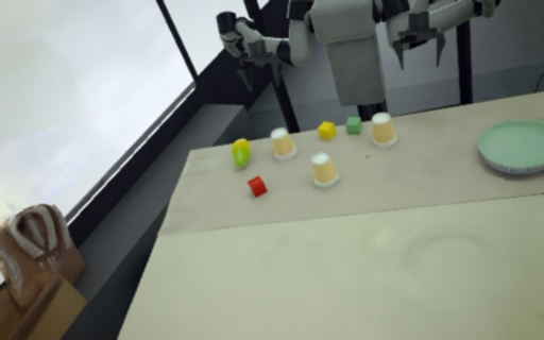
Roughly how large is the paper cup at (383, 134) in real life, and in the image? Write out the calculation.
Real size ≈ 10.1 cm
Edges: (382, 112), (385, 147)
Apparent size = √((385 − 382)² + (147 − 112)²) = 35 px
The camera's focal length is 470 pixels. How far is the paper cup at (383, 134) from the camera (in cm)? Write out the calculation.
Depth = focal length × real size ÷ apparent size = 470 × 10.1 ÷ 35 = 135.6 cm
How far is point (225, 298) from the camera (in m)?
1.143
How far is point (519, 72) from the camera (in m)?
2.690
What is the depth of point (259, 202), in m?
1.359
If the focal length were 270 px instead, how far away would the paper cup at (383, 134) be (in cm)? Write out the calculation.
Depth = focal length × real size ÷ apparent size = 270 × 10.1 ÷ 35 = 77.9 cm
